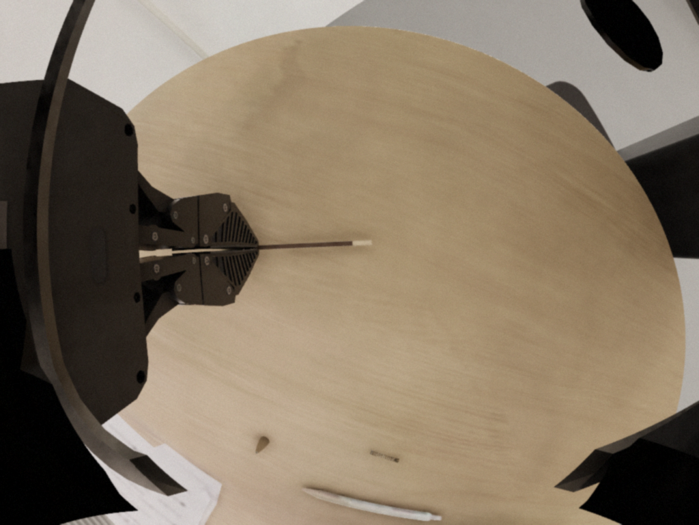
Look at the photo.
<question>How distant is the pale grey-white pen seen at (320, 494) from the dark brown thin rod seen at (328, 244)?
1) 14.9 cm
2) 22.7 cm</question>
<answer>2) 22.7 cm</answer>
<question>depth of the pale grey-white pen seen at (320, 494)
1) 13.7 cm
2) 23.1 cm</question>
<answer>2) 23.1 cm</answer>
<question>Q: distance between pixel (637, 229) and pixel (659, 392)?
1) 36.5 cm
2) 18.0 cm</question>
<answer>2) 18.0 cm</answer>
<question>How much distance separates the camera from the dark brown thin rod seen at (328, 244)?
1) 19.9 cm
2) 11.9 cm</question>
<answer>1) 19.9 cm</answer>
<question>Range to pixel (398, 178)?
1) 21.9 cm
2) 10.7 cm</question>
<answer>1) 21.9 cm</answer>
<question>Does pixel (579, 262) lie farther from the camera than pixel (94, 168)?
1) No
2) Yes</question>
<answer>2) Yes</answer>
